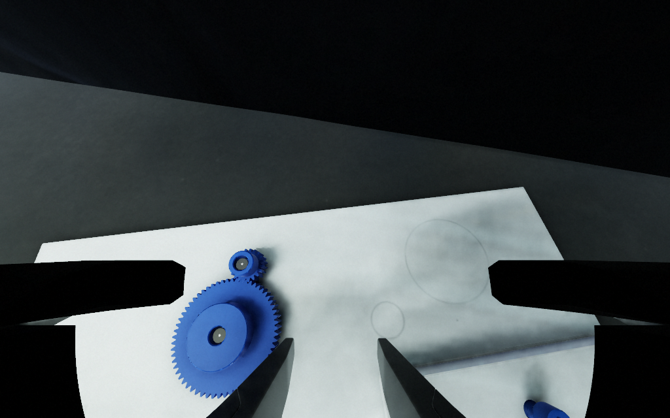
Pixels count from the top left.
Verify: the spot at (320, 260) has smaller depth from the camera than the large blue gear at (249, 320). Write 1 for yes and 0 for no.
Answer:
0
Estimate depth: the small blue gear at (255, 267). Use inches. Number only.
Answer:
5.3
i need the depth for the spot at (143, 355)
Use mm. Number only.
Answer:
127
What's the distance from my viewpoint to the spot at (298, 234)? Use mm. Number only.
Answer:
159
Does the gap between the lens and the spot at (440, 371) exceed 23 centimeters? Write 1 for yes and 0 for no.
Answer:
0
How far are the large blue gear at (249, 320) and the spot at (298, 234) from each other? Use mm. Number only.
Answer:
63
